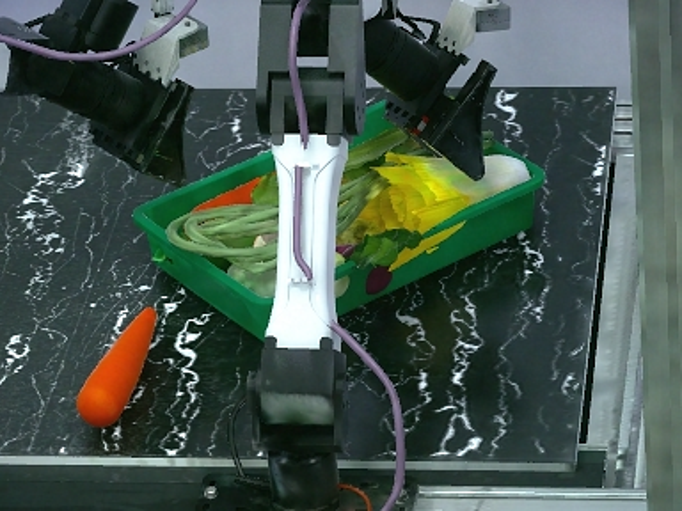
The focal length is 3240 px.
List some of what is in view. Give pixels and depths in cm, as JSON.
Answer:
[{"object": "orange carrot", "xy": [132, 346], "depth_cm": 313.9}]

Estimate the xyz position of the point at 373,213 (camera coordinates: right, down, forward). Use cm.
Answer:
(3.4, -4.3, 333.6)

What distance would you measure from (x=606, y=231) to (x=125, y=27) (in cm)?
58.3

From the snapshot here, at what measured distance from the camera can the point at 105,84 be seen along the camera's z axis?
318.3 centimetres

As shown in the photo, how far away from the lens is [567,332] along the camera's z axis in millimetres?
3179

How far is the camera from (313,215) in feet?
9.522

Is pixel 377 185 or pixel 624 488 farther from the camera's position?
pixel 377 185

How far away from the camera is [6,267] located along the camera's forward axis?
11.040 ft

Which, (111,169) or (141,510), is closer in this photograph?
(141,510)

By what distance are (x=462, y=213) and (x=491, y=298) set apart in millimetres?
91

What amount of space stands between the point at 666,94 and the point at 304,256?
655 millimetres

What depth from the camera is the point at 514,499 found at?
295.1cm

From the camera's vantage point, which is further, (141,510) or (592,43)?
(592,43)

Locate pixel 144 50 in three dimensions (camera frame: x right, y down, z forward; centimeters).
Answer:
(-19.6, -20.5, 324.4)

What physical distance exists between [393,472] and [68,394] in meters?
0.348

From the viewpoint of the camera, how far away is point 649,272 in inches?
94.06

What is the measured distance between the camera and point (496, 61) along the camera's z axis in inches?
142.43

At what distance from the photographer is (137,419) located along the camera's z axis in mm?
3111
